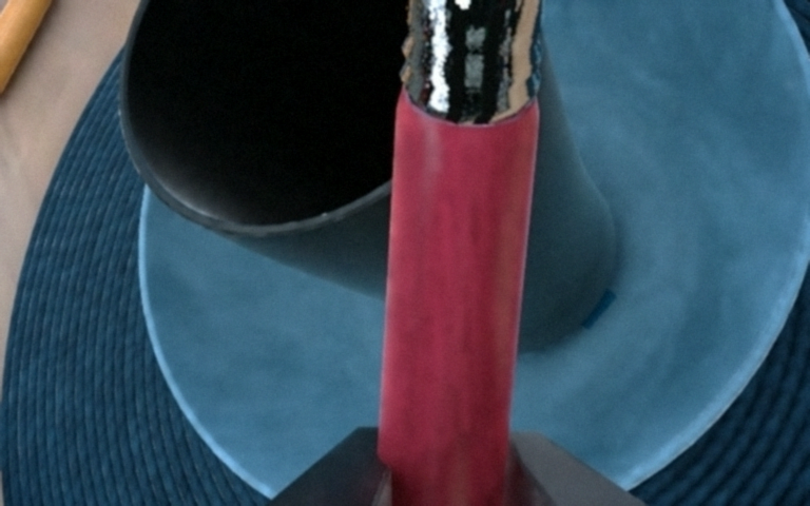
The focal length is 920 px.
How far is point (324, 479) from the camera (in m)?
0.090
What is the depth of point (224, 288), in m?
0.266
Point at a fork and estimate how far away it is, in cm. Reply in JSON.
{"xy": [489, 54], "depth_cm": 6.2}
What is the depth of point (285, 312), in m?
0.279
